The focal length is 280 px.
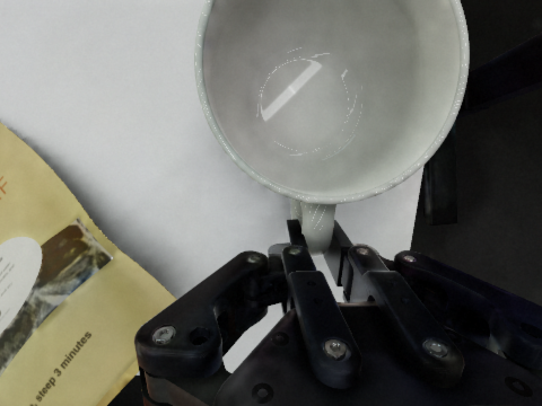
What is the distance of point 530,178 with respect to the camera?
86.9cm

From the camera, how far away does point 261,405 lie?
62mm

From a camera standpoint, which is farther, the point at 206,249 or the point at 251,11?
the point at 206,249

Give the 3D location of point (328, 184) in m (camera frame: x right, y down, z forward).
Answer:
(0.035, -0.011, 0.171)

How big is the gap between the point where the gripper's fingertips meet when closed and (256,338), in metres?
0.11

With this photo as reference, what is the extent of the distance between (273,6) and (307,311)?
164 millimetres

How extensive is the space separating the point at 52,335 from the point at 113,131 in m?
0.14

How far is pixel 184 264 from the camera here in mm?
217

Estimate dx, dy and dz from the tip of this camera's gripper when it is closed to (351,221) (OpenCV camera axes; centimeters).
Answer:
(3.9, -0.4, 4.8)

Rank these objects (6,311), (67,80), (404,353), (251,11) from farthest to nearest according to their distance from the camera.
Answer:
(67,80) > (6,311) > (251,11) > (404,353)

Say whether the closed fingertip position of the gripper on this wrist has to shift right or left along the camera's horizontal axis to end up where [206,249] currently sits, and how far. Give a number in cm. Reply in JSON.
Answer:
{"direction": "left", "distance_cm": 7.3}

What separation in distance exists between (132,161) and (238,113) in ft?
0.29

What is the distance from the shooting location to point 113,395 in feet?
0.70

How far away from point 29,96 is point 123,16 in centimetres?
8.9

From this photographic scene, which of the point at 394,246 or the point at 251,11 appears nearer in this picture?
the point at 251,11

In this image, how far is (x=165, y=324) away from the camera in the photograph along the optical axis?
3.18 inches

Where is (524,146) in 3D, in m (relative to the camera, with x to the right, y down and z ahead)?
(0.772, -0.173, 0.861)

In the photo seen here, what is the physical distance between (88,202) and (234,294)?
0.552ft

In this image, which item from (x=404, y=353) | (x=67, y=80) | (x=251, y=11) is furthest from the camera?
(x=67, y=80)

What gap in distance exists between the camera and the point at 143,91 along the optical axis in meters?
0.21

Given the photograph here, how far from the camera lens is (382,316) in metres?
0.09

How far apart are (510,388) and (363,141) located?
15.2cm

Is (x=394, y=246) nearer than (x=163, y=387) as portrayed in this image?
No

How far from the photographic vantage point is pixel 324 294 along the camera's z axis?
3.50 inches

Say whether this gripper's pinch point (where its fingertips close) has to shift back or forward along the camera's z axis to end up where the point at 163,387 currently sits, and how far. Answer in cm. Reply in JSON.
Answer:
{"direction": "back", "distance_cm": 9.5}

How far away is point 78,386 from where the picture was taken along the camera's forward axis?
16.2cm

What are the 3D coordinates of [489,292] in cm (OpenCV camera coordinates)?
(7.6, 3.1, 9.8)
